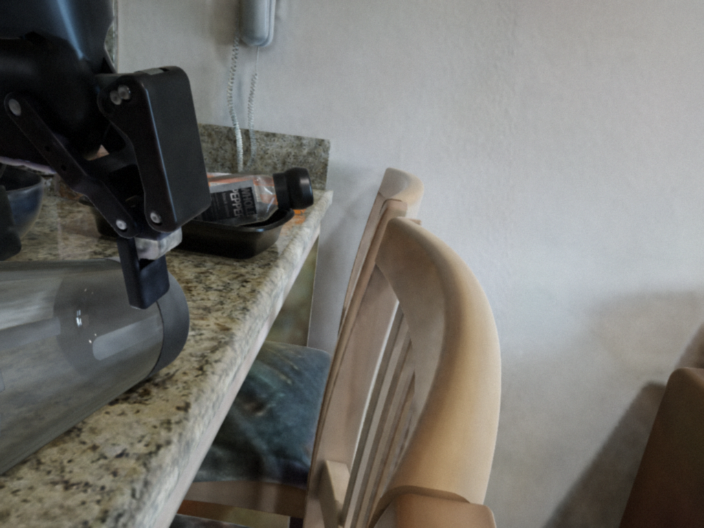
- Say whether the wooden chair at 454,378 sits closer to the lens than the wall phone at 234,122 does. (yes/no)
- Yes
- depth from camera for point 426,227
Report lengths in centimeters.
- Approximately 113.9 cm
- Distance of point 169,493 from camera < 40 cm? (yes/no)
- Yes
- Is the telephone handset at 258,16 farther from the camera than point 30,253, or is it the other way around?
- The telephone handset at 258,16
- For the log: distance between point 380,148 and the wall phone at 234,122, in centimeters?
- Approximately 30.8 cm
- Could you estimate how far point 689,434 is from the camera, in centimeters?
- Approximately 107.0 cm
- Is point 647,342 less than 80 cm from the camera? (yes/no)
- No
